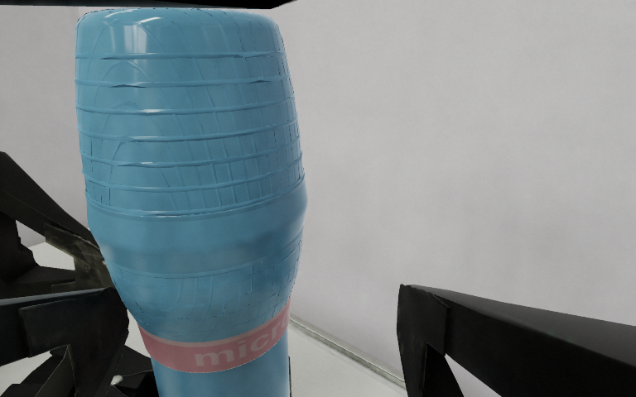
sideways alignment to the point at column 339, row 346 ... right 42 mm
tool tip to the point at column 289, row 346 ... 398 mm
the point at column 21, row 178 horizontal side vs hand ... left
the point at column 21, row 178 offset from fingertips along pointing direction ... 64 mm
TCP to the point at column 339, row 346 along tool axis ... 352 mm
